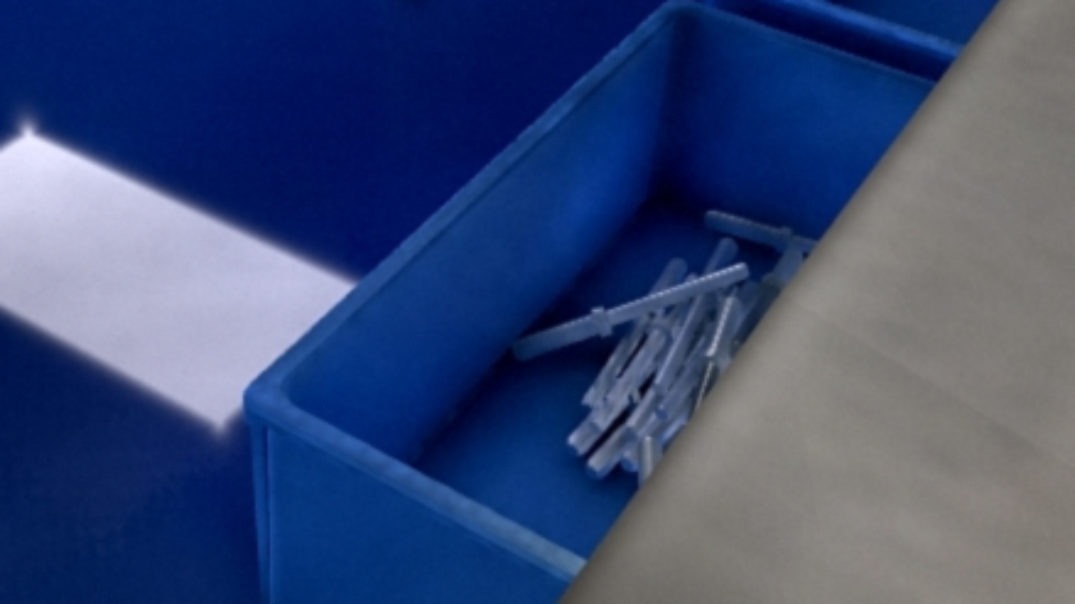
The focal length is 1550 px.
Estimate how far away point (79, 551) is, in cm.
27.0
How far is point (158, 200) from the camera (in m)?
0.349
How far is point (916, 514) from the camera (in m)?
0.117
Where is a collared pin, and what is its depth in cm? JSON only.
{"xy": [563, 335], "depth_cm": 30.0}
